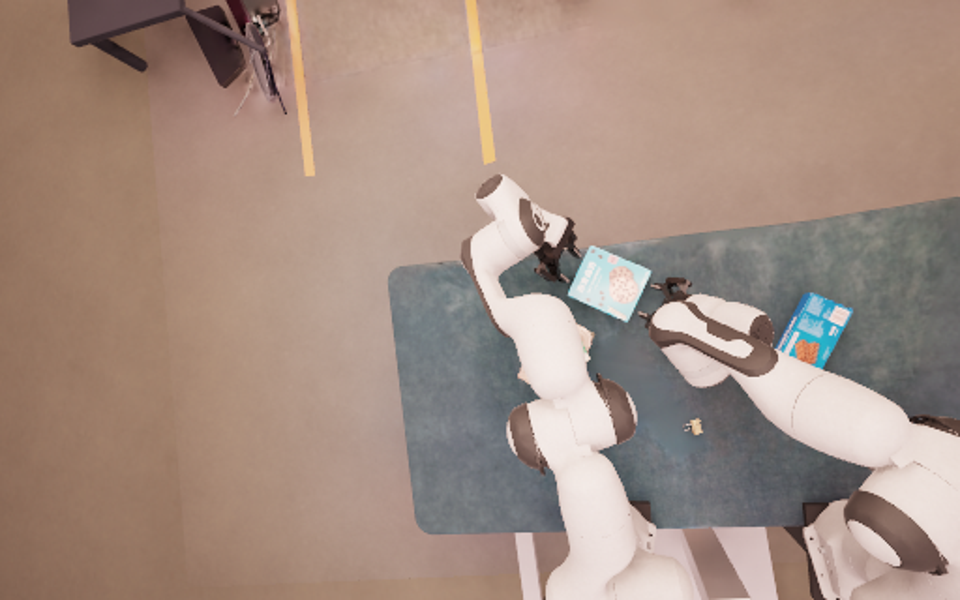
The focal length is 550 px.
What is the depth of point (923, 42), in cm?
187.9
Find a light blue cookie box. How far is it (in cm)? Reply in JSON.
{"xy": [597, 276], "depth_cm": 131.8}
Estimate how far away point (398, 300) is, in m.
1.482
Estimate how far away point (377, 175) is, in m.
2.303
